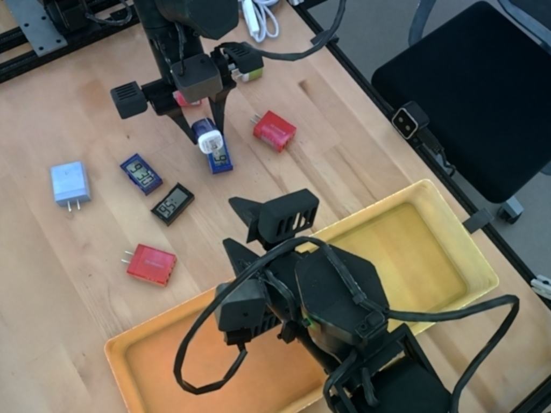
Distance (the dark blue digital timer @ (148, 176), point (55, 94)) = 0.220 m
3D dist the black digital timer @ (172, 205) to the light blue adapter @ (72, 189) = 0.143 m
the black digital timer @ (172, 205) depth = 0.686 m
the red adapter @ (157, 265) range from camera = 0.638 m
